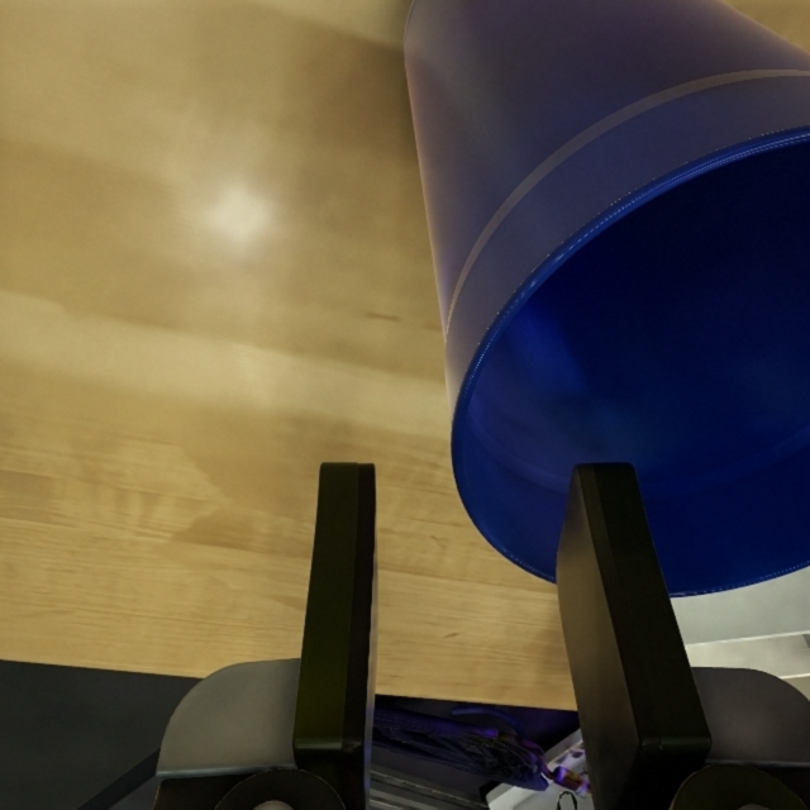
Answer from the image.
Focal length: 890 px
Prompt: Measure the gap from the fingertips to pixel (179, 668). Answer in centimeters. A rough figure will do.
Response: I estimate 34 cm.

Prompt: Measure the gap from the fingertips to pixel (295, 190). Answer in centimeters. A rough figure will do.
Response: I estimate 17 cm.

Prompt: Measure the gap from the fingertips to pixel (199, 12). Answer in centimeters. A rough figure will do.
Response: I estimate 17 cm.

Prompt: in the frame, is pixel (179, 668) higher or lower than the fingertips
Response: Pixel (179, 668) is lower in the frame.

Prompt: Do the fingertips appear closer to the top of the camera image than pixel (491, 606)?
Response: Yes.

